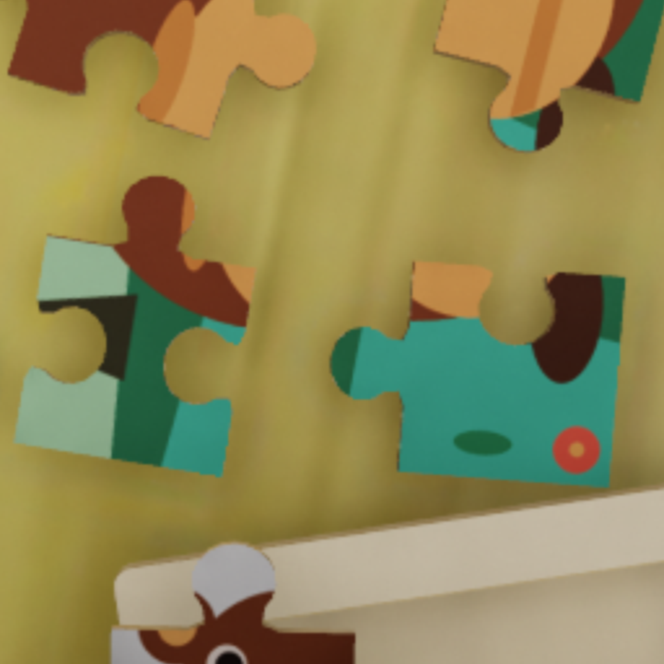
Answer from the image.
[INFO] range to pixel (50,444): 8 in
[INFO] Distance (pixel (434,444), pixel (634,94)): 2 in
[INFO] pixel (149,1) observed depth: 8 in
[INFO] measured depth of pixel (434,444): 8 in
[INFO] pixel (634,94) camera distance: 8 in
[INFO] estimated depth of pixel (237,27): 8 in
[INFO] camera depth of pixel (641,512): 8 in
